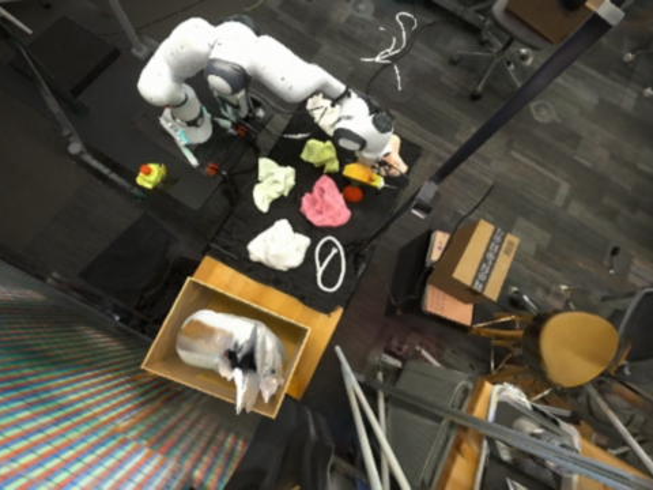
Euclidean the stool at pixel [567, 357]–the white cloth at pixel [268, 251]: 140 cm
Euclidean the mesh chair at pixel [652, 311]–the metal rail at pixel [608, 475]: 125 cm
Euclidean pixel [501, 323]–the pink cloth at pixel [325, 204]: 171 cm
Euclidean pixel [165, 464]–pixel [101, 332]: 101 cm
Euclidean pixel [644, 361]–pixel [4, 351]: 235 cm
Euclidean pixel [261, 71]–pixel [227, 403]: 140 cm
